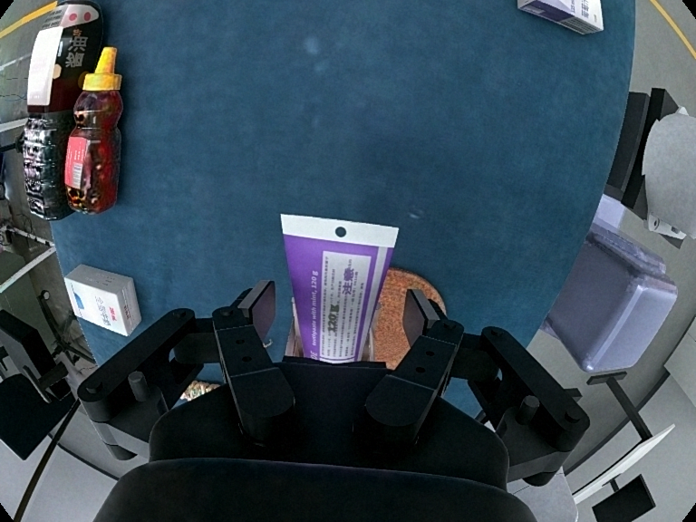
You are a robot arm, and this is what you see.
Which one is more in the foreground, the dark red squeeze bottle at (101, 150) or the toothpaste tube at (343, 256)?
The toothpaste tube.

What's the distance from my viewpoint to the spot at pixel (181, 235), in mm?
270 mm.

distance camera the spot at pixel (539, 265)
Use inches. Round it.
11 in.

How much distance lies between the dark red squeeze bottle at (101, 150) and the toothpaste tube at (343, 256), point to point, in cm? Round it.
25 cm.

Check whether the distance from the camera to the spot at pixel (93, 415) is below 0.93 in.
Nope.

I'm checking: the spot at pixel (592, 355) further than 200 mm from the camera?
Yep.

